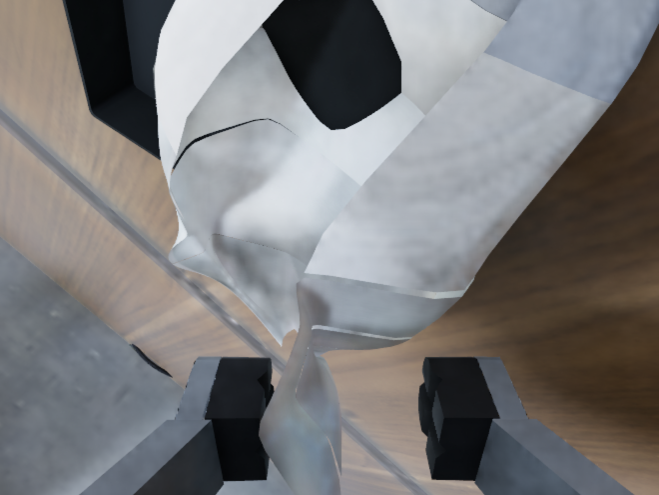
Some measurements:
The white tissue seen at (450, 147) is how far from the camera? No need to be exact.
~6 cm.

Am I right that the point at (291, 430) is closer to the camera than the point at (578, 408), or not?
Yes.

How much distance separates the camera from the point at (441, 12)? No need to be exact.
~8 cm.

